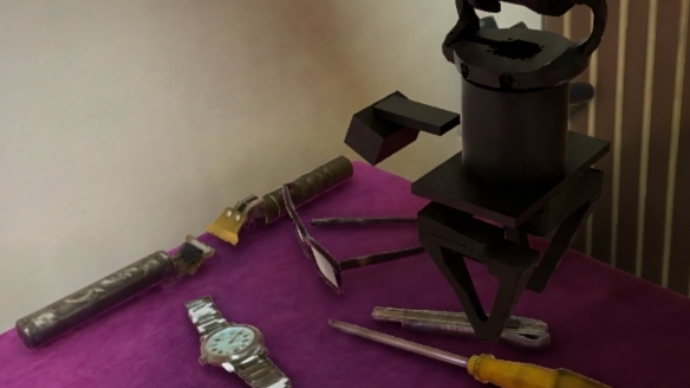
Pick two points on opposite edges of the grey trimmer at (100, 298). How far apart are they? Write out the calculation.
Actual size: about 12.1 cm
Edges: (20, 339), (176, 261)
Size in pixels = sqrt((176 - 20)^2 + (339 - 261)^2) = 174 px
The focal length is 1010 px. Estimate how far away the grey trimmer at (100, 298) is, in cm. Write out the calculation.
Depth = focal length * actual size / size in pixels = 1010 * 12.1 / 174 = 70.2 cm
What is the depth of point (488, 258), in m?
0.526
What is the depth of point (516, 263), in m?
0.521
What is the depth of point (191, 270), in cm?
76.5
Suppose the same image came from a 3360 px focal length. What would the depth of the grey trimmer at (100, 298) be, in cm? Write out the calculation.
Depth = focal length * actual size / size in pixels = 3360 * 12.1 / 174 = 233.7 cm
